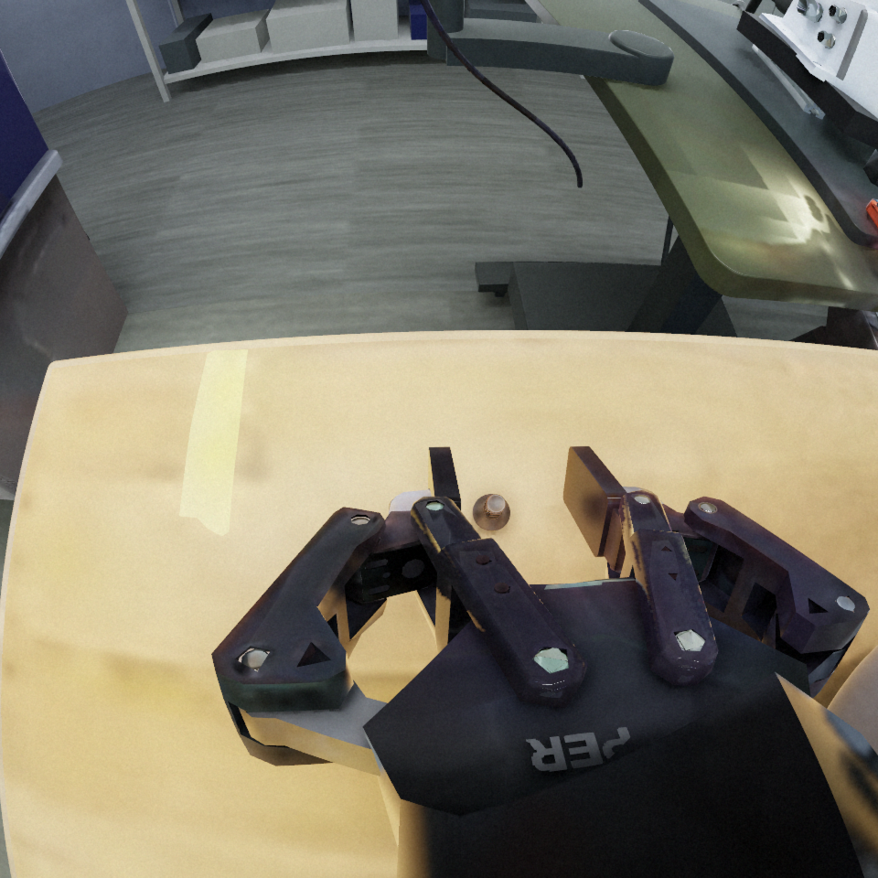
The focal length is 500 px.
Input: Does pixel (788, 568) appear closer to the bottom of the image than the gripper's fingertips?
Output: yes
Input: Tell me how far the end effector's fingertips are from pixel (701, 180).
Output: about 24.3 cm
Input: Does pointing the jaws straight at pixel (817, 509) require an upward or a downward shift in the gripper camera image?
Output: down
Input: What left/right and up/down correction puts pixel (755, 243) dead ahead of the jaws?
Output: 16.9 cm to the right and 9.3 cm up
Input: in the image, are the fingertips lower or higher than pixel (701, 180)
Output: lower
